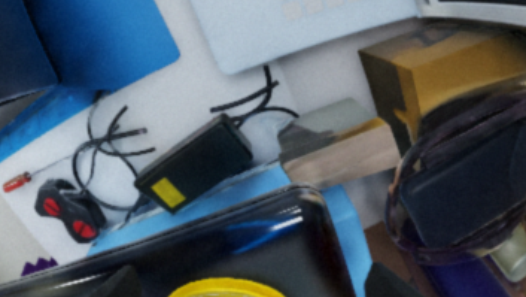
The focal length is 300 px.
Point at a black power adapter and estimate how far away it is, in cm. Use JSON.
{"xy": [219, 158], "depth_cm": 26.4}
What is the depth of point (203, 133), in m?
0.254
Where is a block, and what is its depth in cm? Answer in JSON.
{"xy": [352, 152], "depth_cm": 20.3}
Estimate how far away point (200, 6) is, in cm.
21.8
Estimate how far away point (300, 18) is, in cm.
22.6
